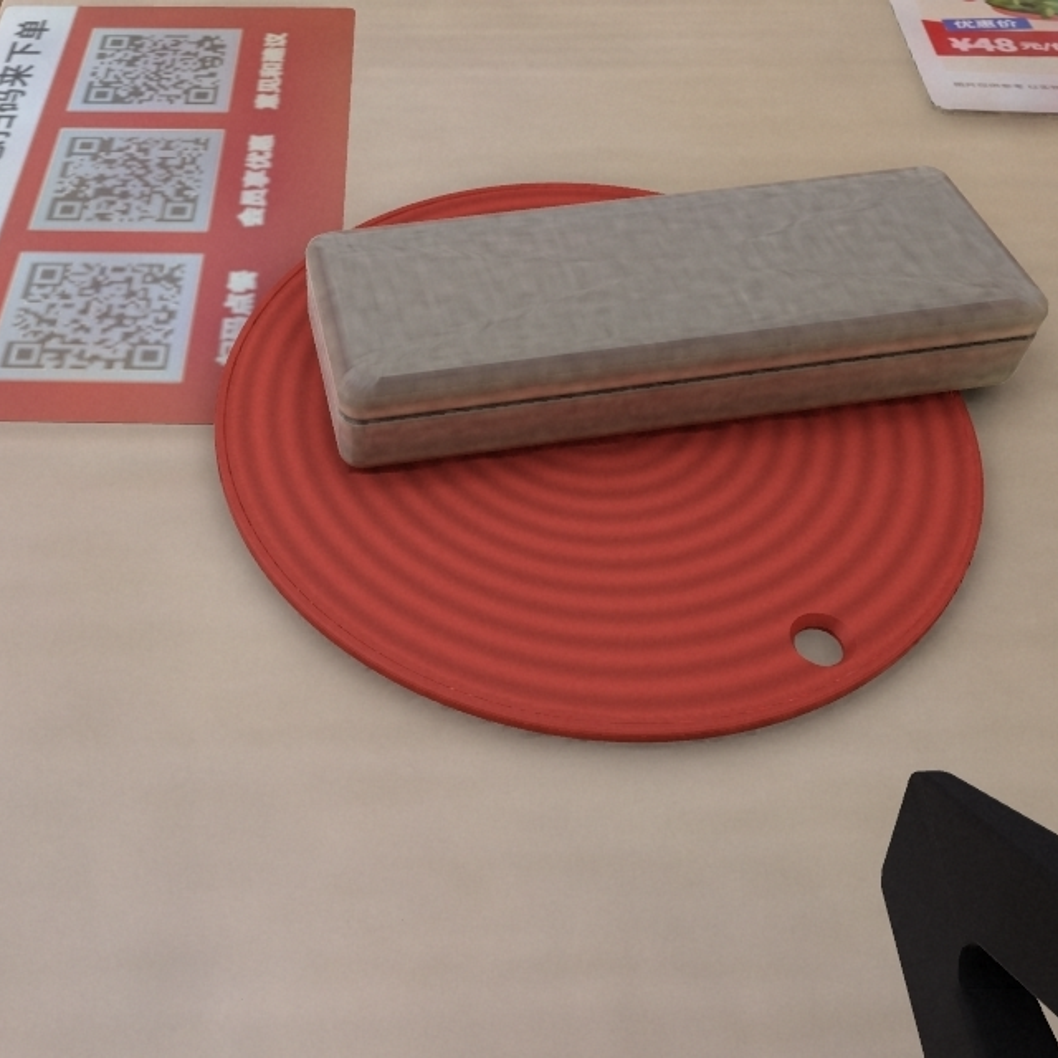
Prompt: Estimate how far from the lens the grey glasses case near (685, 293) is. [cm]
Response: Looks like 27.4cm.

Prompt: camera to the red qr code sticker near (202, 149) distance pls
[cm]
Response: 36.4cm, roughly.

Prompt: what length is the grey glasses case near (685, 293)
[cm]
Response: Best guess, 16.4cm.

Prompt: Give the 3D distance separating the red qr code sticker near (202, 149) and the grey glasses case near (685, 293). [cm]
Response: Best guess: 16.2cm.

